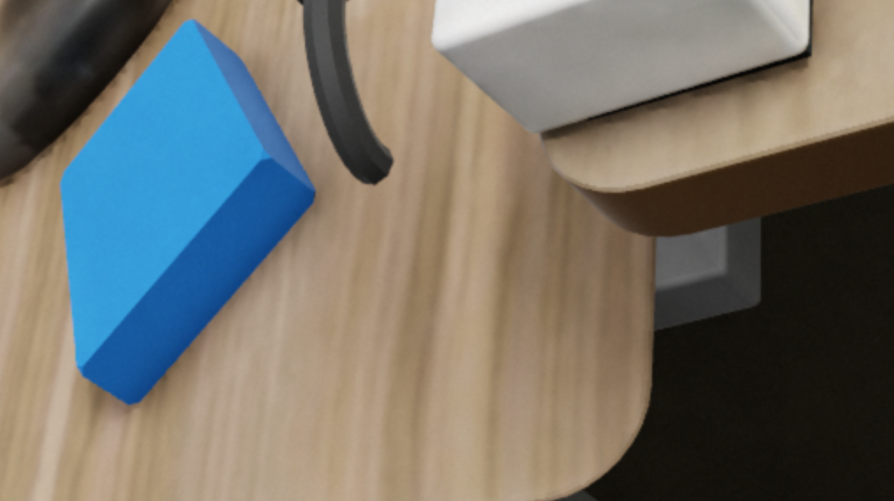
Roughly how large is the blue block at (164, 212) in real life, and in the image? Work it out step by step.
Real span ≈ 10.7 cm
Opposite edges: (72, 324), (262, 95)
Apparent span = √((262 − 72)² + (324 − 95)²) = 298 px
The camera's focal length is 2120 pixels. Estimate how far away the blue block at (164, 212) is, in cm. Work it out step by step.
Distance from the camera = focal length × real span ÷ apparent span = 2120 × 10.7 ÷ 298 = 76.1 cm
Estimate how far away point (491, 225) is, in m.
0.667
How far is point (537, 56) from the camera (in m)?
0.473
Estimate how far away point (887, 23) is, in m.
0.454
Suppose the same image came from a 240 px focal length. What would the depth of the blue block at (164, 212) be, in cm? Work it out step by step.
Distance from the camera = focal length × real span ÷ apparent span = 240 × 10.7 ÷ 298 = 8.6 cm
